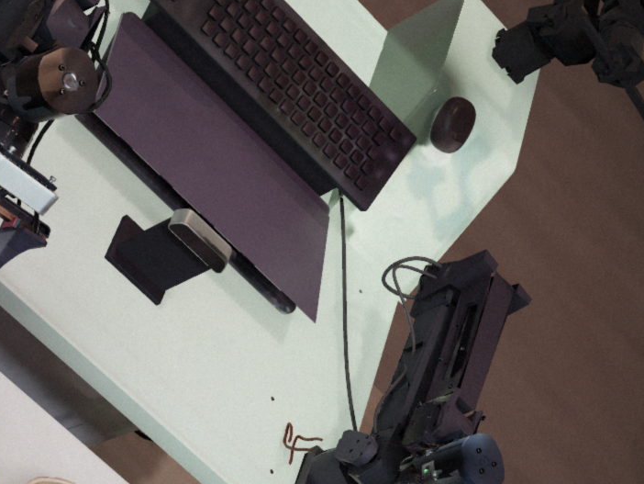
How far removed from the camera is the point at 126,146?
2296 mm

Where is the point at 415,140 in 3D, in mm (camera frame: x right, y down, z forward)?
(112, -122, 2550)

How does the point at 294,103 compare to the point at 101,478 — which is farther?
the point at 294,103

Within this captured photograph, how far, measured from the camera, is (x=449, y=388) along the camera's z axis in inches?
88.68

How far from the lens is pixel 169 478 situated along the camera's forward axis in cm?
325.2

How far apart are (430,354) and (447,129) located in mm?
331

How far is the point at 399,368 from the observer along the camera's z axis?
92.68 inches

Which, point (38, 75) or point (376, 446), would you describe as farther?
point (376, 446)

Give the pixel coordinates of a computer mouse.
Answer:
[447,128]

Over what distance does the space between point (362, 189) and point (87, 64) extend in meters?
0.701

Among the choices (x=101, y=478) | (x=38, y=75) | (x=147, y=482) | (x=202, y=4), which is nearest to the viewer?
(x=38, y=75)

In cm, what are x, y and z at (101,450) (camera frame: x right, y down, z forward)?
(-33.0, 31.1, 317.1)

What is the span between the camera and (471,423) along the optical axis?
7.304ft

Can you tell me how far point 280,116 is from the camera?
2.450 m

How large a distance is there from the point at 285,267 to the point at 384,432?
22.6cm

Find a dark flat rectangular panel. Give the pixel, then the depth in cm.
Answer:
(218,167), 236.3 cm

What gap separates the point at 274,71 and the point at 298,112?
0.185ft

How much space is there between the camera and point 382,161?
252.4 cm

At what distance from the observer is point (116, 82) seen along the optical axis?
2.281 meters
